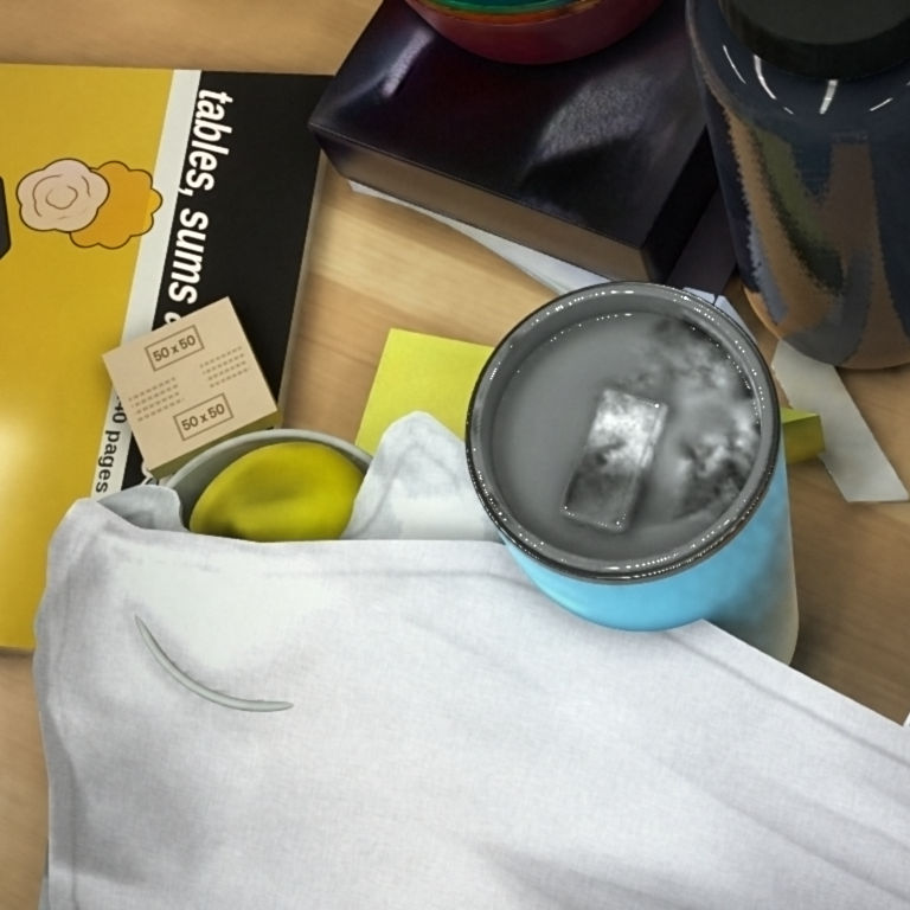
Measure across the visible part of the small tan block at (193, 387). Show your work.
Physical size ≈ 5.0 cm
Opposite edges: (128, 418), (257, 358)
Size in the image = sqrt((257 - 128)^2 + (418 - 358)^2) = 142 px
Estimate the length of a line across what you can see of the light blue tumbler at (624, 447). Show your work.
Physical size ≈ 9.8 cm
Opposite edges: (610, 282), (640, 631)
Size in the image = sqrt((640 - 610)^2 + (631 - 282)^2) = 350 px
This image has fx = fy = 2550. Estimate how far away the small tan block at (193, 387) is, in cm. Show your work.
Distance from the camera = focal length * physical size / size in the image = 2550 * 5.0 / 142 = 89.8 cm
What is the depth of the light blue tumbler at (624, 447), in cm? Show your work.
Distance from the camera = focal length * physical size / size in the image = 2550 * 9.8 / 350 = 71.4 cm
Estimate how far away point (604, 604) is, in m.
0.706
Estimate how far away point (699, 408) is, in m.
0.706
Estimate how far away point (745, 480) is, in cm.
69.7
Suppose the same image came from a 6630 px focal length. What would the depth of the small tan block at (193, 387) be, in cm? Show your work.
Distance from the camera = focal length * physical size / size in the image = 6630 * 5.0 / 142 = 233.5 cm
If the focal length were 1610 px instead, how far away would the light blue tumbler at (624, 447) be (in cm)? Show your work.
Distance from the camera = focal length * physical size / size in the image = 1610 * 9.8 / 350 = 45.1 cm
